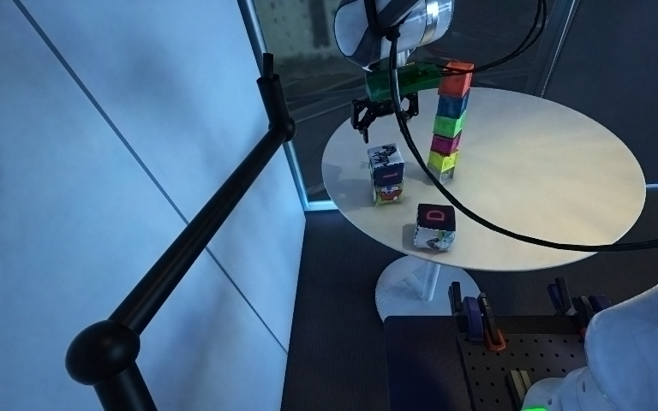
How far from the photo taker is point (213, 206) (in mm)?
262

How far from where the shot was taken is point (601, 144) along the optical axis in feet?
2.86

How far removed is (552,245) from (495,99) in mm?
1083

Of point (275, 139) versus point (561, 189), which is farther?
point (561, 189)

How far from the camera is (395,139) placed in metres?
1.05

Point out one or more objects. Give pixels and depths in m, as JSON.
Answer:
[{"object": "blue cube", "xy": [456, 103], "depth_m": 0.670}, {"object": "yellow-green cube", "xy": [439, 164], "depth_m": 0.801}, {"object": "zebra patterned cube", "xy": [391, 174], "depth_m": 0.727}, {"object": "magenta cube", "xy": [450, 144], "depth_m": 0.748}, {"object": "colourful patterned cube", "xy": [381, 197], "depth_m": 0.798}, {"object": "black white cube", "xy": [434, 229], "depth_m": 0.643}]

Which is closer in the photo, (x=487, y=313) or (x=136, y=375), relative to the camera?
(x=136, y=375)

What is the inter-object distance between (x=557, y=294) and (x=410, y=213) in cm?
38.9

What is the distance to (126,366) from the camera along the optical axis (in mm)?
179

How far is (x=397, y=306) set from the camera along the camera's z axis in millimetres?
1691

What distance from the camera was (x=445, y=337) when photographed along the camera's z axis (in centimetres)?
59.6

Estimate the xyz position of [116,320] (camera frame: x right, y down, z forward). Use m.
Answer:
(-0.137, 0.074, 0.186)

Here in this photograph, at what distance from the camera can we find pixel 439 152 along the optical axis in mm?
783

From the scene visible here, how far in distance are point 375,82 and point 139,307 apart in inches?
18.99

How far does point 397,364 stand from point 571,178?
0.70 metres

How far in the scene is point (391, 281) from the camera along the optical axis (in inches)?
71.15

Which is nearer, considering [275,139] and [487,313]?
[275,139]

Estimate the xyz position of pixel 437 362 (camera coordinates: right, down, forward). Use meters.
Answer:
(0.213, 0.309, 0.566)
